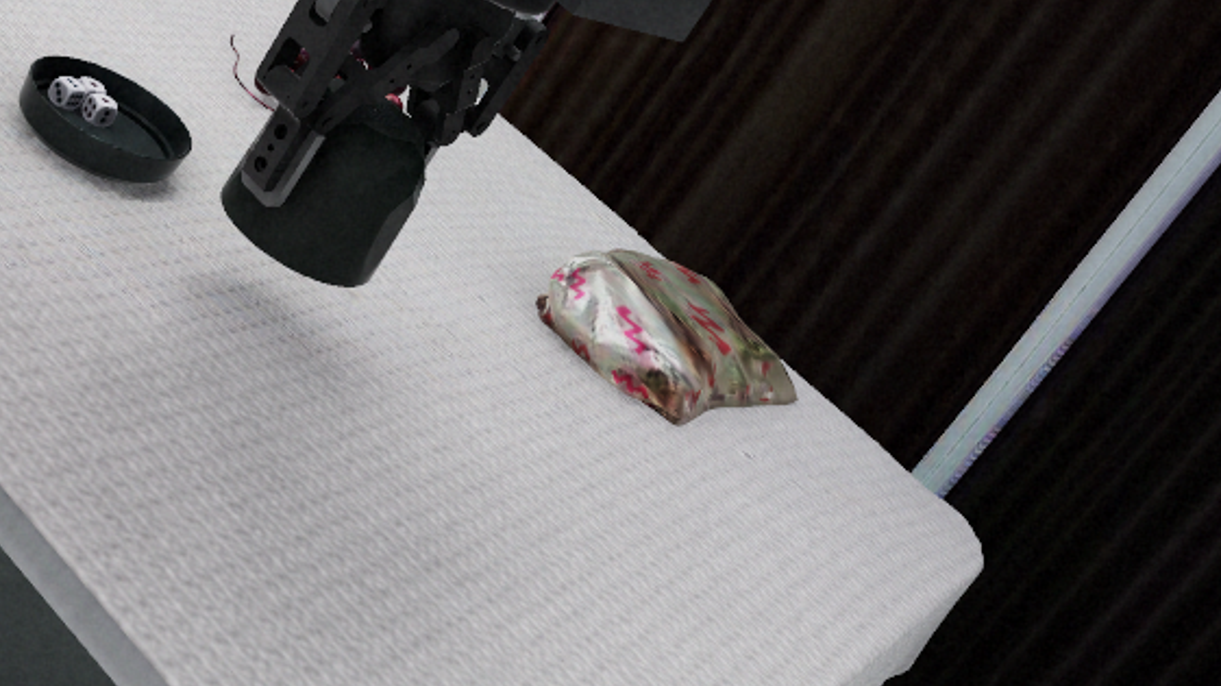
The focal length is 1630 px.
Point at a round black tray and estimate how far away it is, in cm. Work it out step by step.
Location: (136, 140)
Edge pixels: (24, 83), (182, 162)
Apparent size = √((182 - 24)² + (162 - 83)²) = 177 px
Real size ≈ 7.7 cm
Distance from the camera = focal length × real size / apparent size = 1630 × 7.7 / 177 = 70.9 cm
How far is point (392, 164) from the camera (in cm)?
66.3
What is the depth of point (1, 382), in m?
0.563
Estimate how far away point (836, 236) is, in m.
1.283
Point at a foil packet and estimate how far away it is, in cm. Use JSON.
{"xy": [695, 345], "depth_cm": 91.7}
